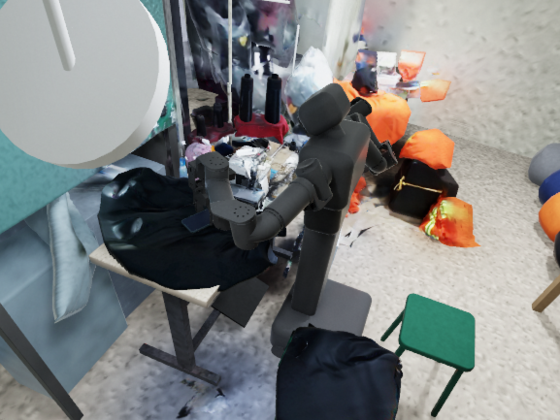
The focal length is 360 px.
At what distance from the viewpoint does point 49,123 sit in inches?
19.42

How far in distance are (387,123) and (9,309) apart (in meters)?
2.545

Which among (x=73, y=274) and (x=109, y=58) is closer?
(x=109, y=58)

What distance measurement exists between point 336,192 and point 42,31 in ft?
3.018

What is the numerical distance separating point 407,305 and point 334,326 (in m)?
0.384

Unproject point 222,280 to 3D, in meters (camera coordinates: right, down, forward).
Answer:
(-0.202, 0.268, 1.290)

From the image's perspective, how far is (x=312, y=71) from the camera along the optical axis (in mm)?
2795

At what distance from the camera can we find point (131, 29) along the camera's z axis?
48.7 cm

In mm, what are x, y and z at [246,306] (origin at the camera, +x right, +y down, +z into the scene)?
(-191, 584, 2052)

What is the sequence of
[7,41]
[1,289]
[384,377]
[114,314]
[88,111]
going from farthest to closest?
[114,314] > [1,289] > [384,377] > [7,41] > [88,111]

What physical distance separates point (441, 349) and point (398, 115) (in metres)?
1.879

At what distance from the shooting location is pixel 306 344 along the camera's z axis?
1.288m

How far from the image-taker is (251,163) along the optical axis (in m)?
1.594

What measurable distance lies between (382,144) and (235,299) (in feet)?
3.808

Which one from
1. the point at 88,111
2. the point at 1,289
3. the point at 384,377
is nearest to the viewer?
the point at 88,111

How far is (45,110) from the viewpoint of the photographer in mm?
497

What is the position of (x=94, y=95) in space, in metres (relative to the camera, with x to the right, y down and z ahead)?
(-0.224, -0.133, 0.486)

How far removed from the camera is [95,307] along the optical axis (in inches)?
65.13

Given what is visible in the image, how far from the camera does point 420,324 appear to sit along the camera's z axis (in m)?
1.575

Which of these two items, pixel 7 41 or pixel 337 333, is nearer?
pixel 7 41

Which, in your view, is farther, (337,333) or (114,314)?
(114,314)

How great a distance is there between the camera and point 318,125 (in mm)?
1274

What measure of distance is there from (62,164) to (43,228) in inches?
40.93
